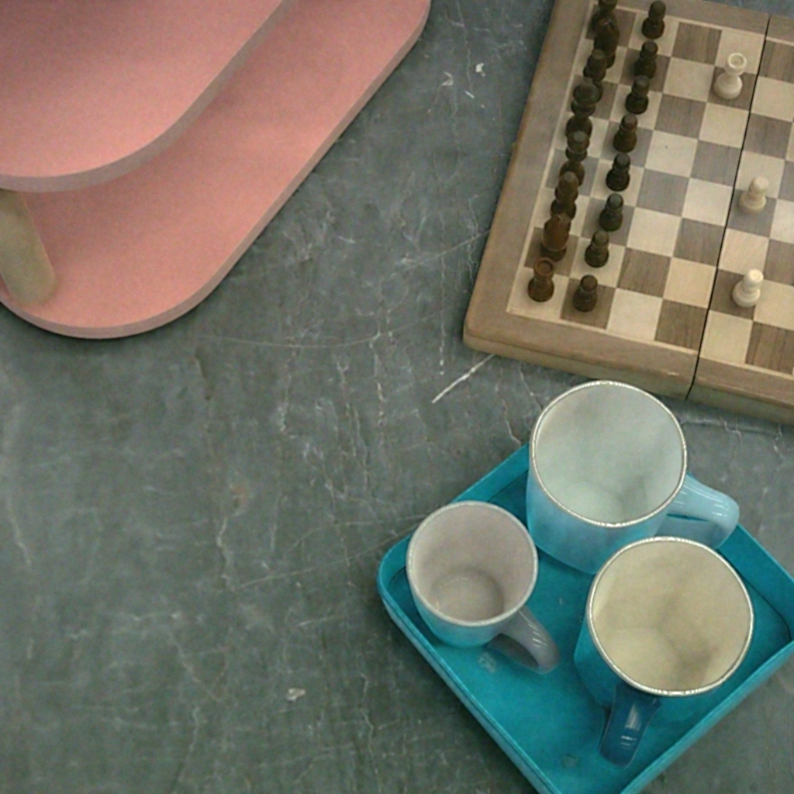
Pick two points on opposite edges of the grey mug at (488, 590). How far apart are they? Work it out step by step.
Real size ≈ 6.6 cm
Opposite edges: (417, 607), (535, 579)
Size in the image = √((535 − 417)² + (607 − 579)²) = 121 px
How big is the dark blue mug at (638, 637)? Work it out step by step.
Real size ≈ 8.4 cm
Opposite edges: (590, 587), (701, 703)
Size in the image = √((701 − 590)² + (703 − 587)²) = 161 px
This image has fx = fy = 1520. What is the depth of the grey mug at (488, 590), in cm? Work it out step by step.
Distance = focal length × real size ÷ size in the image = 1520 × 6.6 ÷ 121 = 82.9 cm
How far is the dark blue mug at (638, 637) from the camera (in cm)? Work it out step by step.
Distance = focal length × real size ÷ size in the image = 1520 × 8.4 ÷ 161 = 79.3 cm
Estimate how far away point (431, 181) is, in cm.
101.9
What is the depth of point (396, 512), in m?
0.921
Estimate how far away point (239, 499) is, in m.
0.925
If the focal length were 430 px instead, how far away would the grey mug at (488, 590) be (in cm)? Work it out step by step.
Distance = focal length × real size ÷ size in the image = 430 × 6.6 ÷ 121 = 23.5 cm
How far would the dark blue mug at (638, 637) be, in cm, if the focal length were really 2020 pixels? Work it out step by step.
Distance = focal length × real size ÷ size in the image = 2020 × 8.4 ÷ 161 = 105.4 cm
